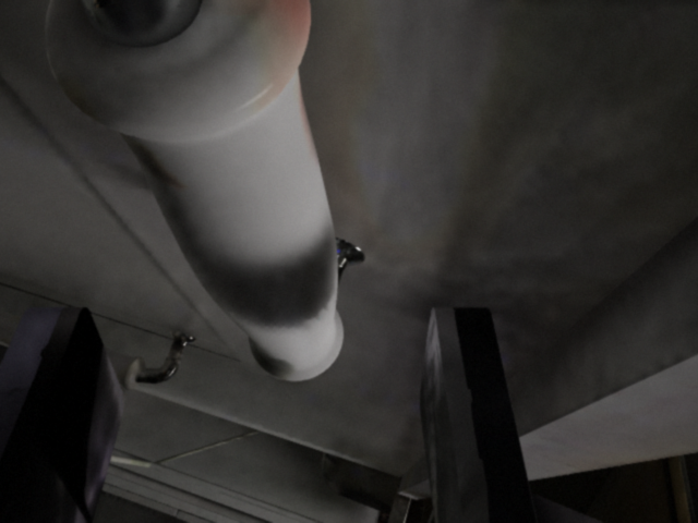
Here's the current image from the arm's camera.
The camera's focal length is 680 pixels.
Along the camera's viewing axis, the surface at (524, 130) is 0.093 m out.
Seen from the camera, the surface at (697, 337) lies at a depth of 0.093 m.
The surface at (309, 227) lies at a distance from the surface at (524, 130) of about 0.038 m.
